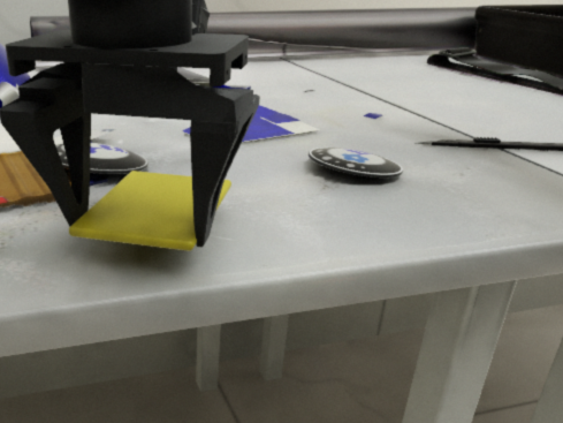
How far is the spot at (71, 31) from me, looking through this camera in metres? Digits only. 0.268
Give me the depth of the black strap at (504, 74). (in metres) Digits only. 0.866
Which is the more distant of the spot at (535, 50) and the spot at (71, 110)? spot at (535, 50)
